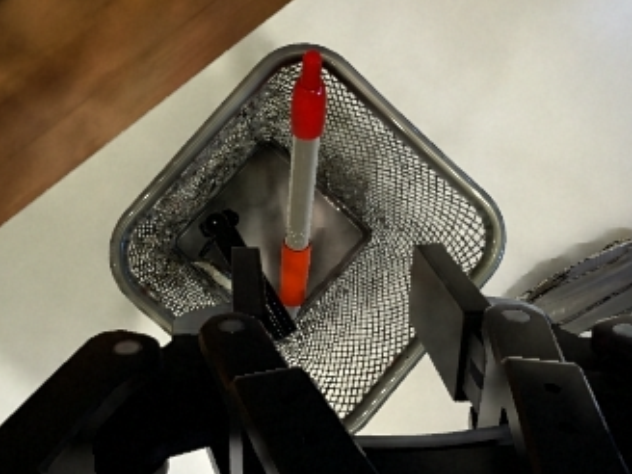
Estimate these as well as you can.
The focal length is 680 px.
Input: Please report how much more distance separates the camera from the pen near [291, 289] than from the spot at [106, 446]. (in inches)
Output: approx. 6.8 in
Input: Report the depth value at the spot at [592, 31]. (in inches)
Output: approx. 13.6 in
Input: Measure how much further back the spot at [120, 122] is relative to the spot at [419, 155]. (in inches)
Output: approx. 31.2 in
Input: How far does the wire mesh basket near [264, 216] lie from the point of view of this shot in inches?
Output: approx. 12.4 in
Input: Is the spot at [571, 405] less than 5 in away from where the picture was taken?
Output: yes
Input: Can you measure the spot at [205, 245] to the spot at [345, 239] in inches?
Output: approx. 2.6 in
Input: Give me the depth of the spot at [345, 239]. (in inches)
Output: approx. 12.6 in
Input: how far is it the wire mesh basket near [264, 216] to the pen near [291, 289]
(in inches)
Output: approx. 1.7 in
